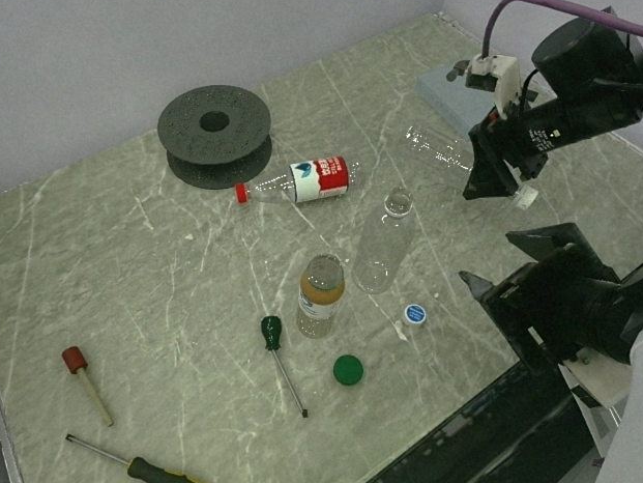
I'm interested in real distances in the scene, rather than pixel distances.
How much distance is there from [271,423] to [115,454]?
197 mm

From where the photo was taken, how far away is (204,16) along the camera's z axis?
709 millimetres

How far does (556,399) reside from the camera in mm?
559

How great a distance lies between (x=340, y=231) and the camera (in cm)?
67.7

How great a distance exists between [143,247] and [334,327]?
13.05 inches

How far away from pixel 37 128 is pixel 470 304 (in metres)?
0.760

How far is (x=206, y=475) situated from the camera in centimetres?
47.1

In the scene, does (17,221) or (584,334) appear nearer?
(584,334)

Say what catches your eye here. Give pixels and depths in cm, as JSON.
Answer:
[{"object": "clear bottle", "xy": [379, 259], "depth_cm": 52.8}, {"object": "long screwdriver", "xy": [268, 333], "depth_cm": 54.6}, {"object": "dark grey round spool", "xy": [218, 125], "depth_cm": 74.6}, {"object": "toy mallet", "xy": [72, 354], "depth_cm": 50.7}]

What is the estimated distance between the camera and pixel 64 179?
0.693 metres

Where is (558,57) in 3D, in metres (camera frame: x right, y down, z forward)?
(0.224, -0.177, 0.422)

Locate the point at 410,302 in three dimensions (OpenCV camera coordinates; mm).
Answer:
(127, 91, 618)

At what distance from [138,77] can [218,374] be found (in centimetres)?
54.0

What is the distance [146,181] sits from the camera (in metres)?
0.704

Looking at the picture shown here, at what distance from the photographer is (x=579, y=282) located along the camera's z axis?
1.202 feet

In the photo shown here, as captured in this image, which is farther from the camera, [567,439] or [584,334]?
[567,439]

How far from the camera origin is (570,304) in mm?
355

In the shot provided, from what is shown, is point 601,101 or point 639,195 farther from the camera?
point 639,195
